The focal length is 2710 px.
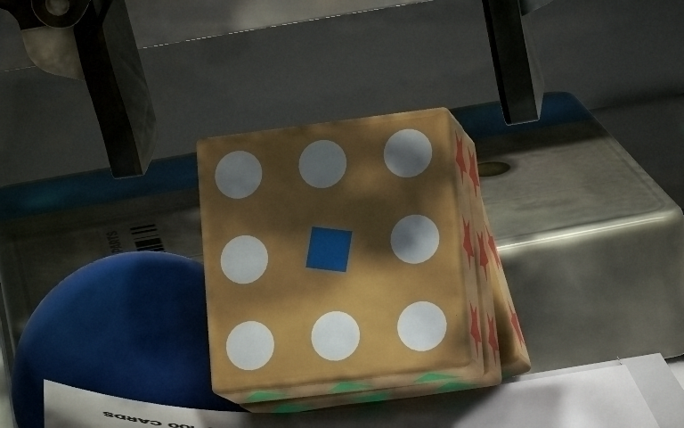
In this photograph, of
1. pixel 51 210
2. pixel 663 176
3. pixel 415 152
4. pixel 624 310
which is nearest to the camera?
pixel 415 152

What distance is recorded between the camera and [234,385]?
0.575 metres

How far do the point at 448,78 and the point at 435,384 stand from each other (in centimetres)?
29.3

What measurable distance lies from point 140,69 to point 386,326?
0.083 m

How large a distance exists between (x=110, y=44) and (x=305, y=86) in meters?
0.283

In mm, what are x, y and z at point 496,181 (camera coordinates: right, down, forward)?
(40, -9, 709)

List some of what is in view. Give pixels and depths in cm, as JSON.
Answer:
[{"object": "puzzle cube", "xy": [402, 293], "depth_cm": 57.0}]

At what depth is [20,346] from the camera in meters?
0.621

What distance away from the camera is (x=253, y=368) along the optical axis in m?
0.574

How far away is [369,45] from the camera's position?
0.861 meters

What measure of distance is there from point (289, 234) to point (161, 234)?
0.129 meters

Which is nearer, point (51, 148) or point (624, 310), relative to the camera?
point (624, 310)

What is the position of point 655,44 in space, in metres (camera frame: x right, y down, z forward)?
(0.101, -0.055, 0.878)

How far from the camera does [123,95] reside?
0.583m

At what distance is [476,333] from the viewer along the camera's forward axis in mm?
575

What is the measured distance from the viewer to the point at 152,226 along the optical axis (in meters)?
0.708

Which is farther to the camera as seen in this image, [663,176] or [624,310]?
[663,176]

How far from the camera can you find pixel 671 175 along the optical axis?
813 mm
